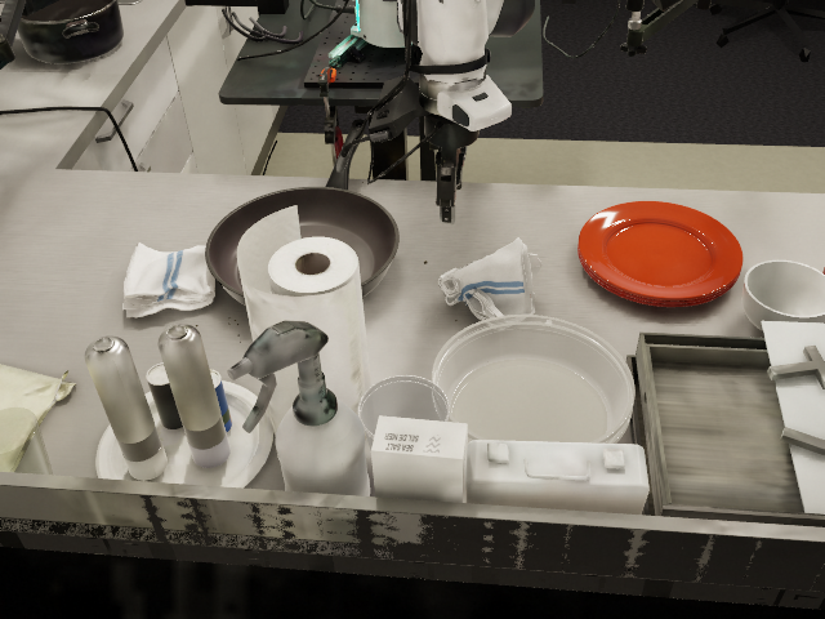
Not the length, the width: how wide is the grinder at (201, 391)?
Answer:
around 0.05 m
Compare the white towel at (191, 277) with the grinder at (201, 391): which one is closer to the camera?
Answer:
the grinder
What's the 3D distance the grey tray at (743, 426) to the sea salt box at (437, 470)?
Answer:
around 0.42 m
Of the grey tray at (743, 426) and the sea salt box at (437, 470), which one is farther from the camera?
Answer:
the grey tray
between the red plate at (640, 234) and the black pot at (62, 39) which is further from camera
Answer:
the black pot
